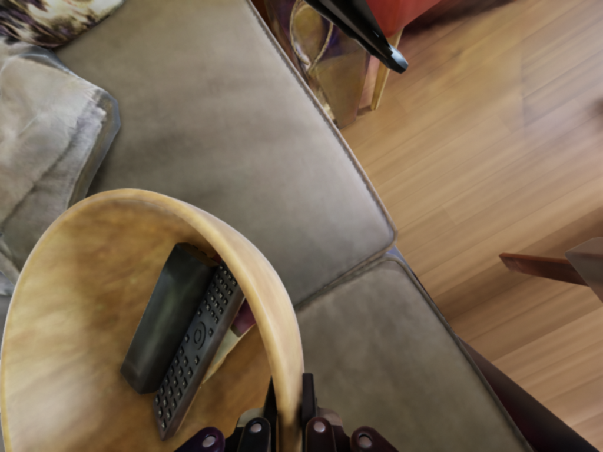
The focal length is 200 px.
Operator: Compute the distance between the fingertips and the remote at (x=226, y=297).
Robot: 3.8 inches.
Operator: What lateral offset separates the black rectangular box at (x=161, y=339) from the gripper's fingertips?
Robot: 5.3 inches left.
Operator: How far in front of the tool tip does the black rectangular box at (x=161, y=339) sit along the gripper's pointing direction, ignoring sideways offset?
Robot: 2.8 inches.
